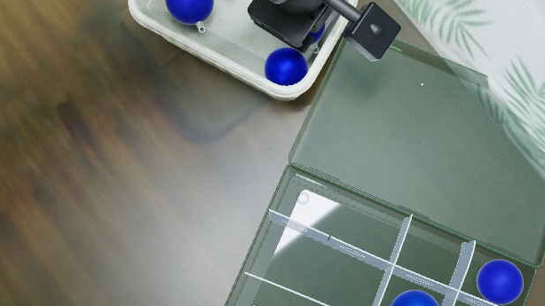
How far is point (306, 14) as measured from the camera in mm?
579

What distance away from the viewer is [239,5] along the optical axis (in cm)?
71.3

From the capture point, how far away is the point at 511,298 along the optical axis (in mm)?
580

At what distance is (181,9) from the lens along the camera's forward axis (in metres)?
0.667

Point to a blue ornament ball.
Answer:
(193, 3)

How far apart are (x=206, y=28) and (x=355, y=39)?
228 millimetres

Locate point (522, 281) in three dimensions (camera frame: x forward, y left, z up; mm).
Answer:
(584, -270, -139)

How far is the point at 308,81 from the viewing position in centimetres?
61.5

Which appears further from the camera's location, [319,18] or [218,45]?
[218,45]

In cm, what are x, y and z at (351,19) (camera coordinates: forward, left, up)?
(55.6, -7.8, 12.9)

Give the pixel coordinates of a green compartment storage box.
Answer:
[317, 276]

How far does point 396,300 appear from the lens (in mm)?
595

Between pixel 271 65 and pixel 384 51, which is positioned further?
pixel 271 65

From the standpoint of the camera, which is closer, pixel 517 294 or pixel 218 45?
pixel 517 294

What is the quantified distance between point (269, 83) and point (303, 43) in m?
0.055

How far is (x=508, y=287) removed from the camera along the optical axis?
0.576 meters

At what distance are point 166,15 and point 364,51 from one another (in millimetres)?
267

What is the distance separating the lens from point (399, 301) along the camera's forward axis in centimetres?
58.8

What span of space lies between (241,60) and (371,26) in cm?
19.7
